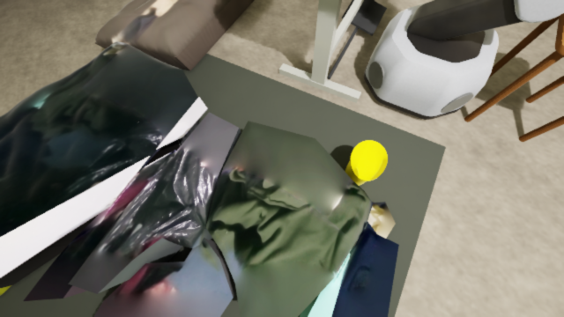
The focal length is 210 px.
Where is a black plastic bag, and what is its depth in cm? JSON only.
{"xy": [151, 223], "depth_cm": 75.3}
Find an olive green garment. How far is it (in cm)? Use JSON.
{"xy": [278, 180], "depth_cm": 81.8}
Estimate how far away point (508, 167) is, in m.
1.041
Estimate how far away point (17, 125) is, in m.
0.984
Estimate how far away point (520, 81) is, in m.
0.864
